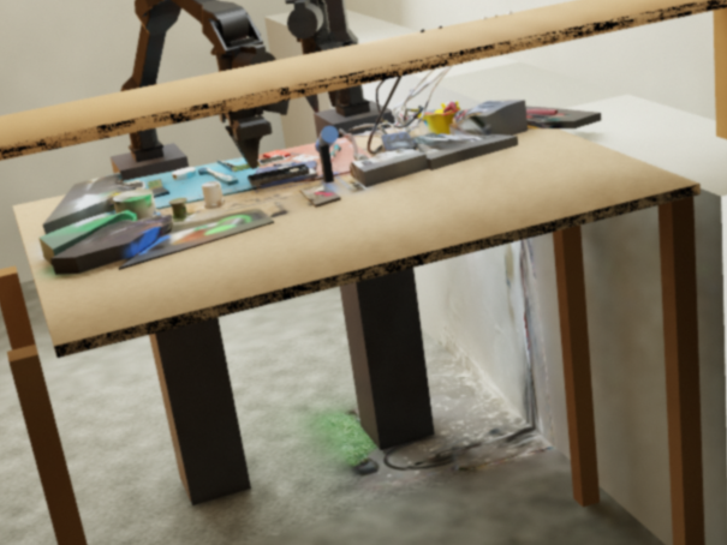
1. From the camera's point of view, how much farther is the spot at (430, 339) than the spot at (520, 509)?
2.9 ft
2. How far is the dark grey block at (507, 111) to the spot at (376, 425)?
3.0 ft
3. i need the depth for the dark grey block at (507, 111)
7.4 ft
